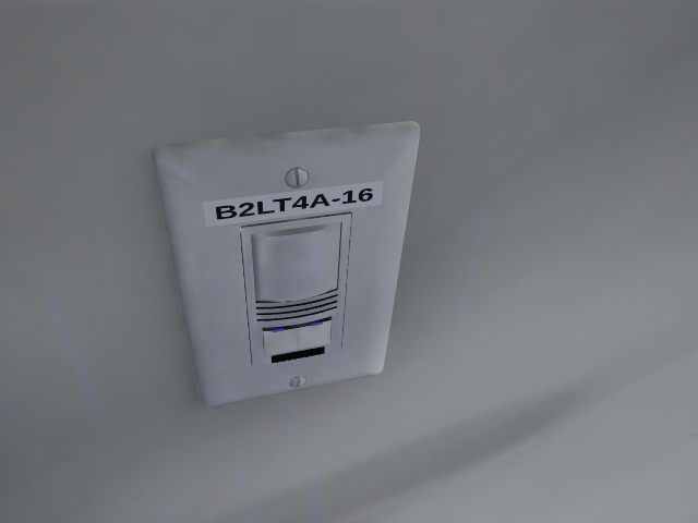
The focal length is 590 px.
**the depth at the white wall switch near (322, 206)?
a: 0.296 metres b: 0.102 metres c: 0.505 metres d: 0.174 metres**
d

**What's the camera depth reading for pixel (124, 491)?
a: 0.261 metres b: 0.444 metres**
a

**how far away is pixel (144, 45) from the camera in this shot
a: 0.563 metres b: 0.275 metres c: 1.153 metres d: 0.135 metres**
d

